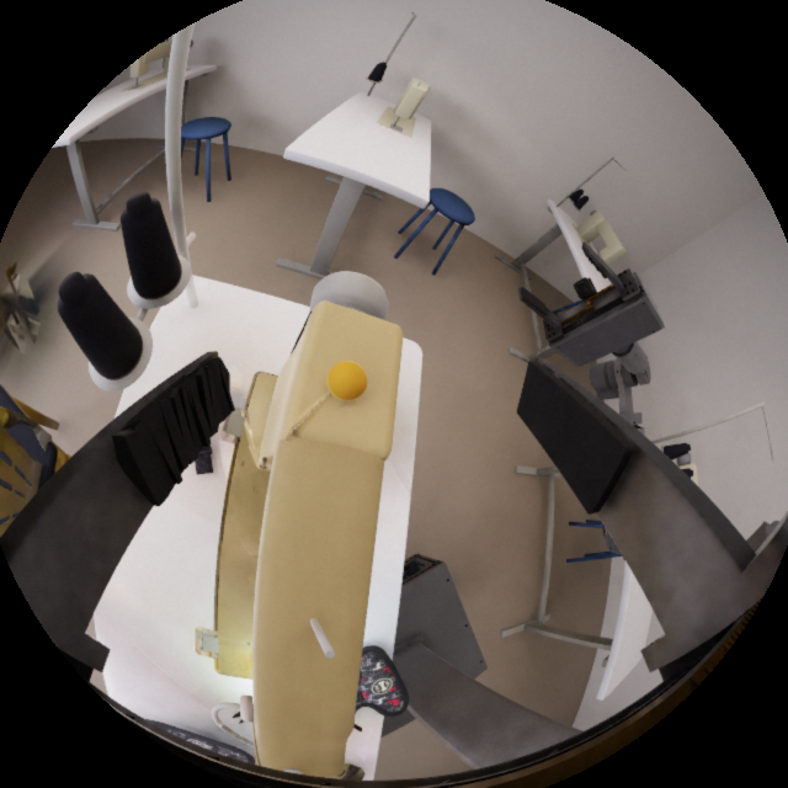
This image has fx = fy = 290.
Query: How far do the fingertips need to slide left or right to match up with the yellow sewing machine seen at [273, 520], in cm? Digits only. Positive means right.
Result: -6.4
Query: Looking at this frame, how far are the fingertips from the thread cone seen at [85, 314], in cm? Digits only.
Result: 23.3
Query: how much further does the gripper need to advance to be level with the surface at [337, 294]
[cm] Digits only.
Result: 18.1
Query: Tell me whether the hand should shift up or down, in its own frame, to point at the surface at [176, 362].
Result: down
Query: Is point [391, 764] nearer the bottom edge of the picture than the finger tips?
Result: yes
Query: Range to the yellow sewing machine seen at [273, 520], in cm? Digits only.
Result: 15.1
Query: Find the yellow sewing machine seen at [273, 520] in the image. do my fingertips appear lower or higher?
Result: higher
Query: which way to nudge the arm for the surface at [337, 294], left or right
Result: left
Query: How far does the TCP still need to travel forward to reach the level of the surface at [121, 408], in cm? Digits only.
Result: 18.9
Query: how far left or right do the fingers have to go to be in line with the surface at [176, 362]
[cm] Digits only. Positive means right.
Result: -30.8
